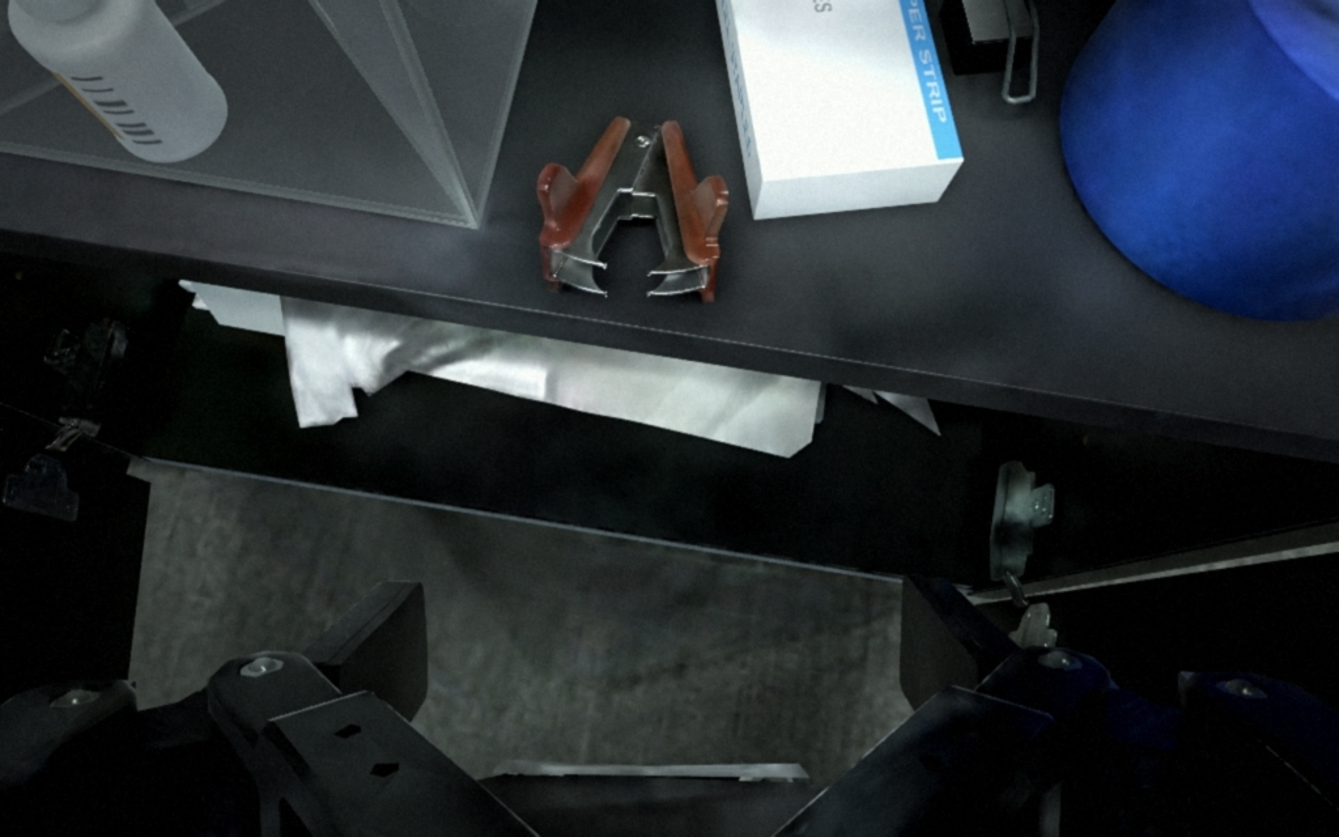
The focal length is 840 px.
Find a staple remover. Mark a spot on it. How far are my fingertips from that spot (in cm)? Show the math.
Where the fingertips would meet: at (664, 608), depth ≈ 16.3 cm
Staple remover: at (574, 220), depth ≈ 20.6 cm
Ahead = object depth - fingertip depth = 20.6 - 16.3 = 4.3 cm
Right of the fingertips ≈ -2.2 cm
Down from the fingertips ≈ -8.6 cm
Total distance = sqrt(ahead^2 + right^2 + down^2) = sqrt(4.3^2 + (-2.2)^2 + (-8.6)^2) = 9.9 cm
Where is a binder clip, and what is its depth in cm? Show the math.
Position in the image: (997, 41)
Opposite edges: (948, 52), (1037, 52)
Apparent size = 1037 - 948 = 89 px
Real size ≈ 2.6 cm
Distance from the camera = focal length * real size / apparent size = 840 * 2.6 / 89 = 24.5 cm
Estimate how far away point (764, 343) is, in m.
0.226
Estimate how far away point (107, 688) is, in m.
0.099
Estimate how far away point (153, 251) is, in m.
0.228
